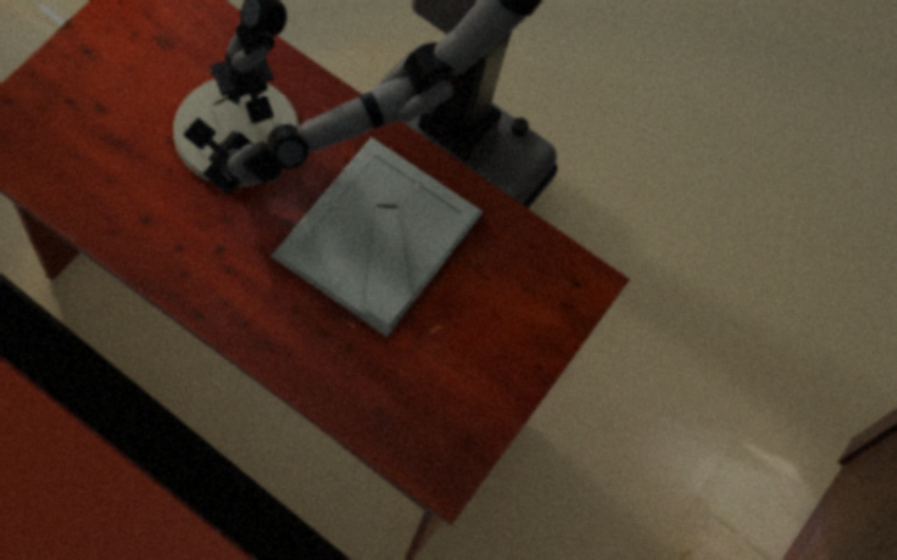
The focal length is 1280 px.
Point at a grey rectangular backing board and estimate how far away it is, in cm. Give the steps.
Position in the image: (409, 226)
Opposite edges: (338, 199), (418, 266)
Size in pixels = sqrt((418 - 338)^2 + (266 - 199)^2) = 104 px
Real size ≈ 20.0 cm
Depth = focal length * real size / size in pixels = 1280 * 20.0 / 104 = 246.2 cm
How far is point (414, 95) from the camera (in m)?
2.221
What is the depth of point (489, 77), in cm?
287.6
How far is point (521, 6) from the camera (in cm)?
209.5
